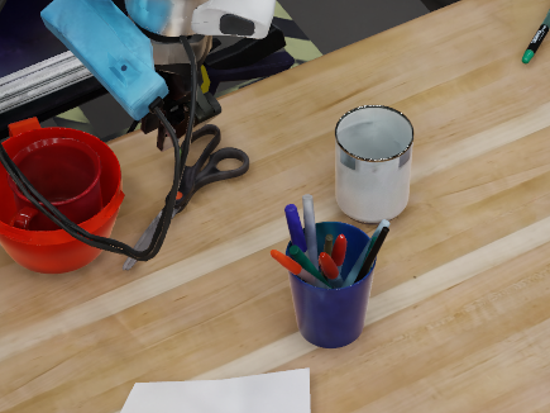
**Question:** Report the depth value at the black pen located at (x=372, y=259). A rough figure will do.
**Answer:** 175 cm.

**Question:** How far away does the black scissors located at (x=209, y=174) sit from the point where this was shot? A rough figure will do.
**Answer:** 196 cm.

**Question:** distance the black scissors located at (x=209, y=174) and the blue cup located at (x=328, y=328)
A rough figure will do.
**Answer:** 24 cm.

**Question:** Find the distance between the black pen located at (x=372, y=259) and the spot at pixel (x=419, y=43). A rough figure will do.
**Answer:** 42 cm.

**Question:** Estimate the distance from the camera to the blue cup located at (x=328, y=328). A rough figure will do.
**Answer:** 180 cm.

